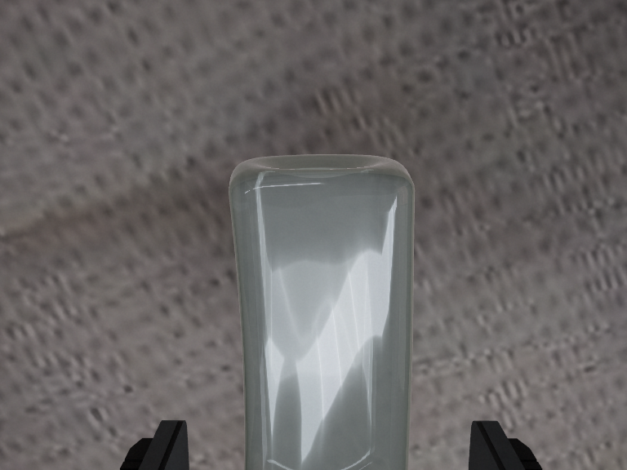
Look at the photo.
- What's the camera's distance to the spot at (564,148)?
a: 117 millimetres b: 227 millimetres
- b
- If you stretched a string from the clear bottle at pixel (356,361) straight to the spot at (121,99), how long would it be?
a: 81 millimetres b: 51 millimetres c: 130 millimetres d: 32 millimetres
- c
- The spot at (611,454) is further than the clear bottle at pixel (356,361) by how much?
a: 125 millimetres b: 76 millimetres
- b
- Looking at this photo, what's the depth of the spot at (583,279)?
a: 238 millimetres b: 341 millimetres c: 488 millimetres
- a
